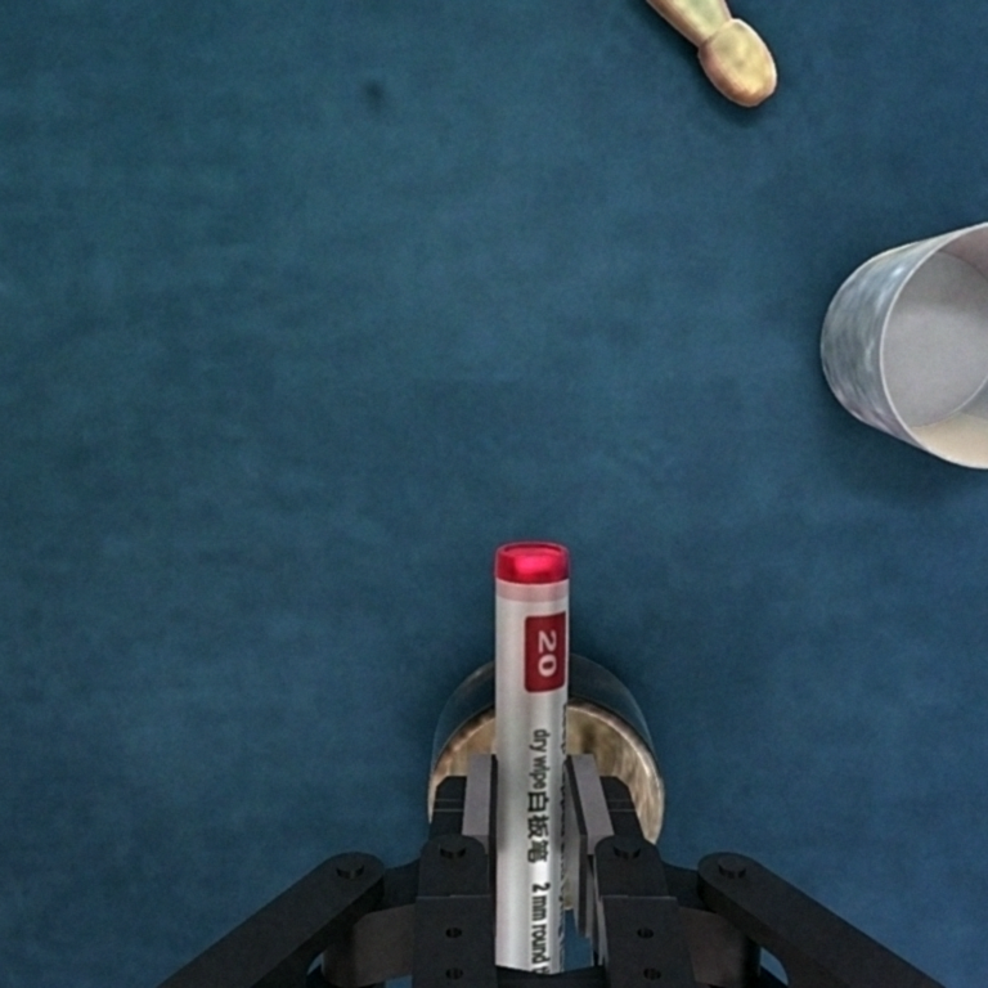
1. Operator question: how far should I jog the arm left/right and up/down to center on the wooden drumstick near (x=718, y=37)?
4.4cm to the right; 17.3cm up
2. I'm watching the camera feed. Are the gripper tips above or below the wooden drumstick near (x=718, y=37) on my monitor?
below
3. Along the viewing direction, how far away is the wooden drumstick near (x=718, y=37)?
~22.2cm
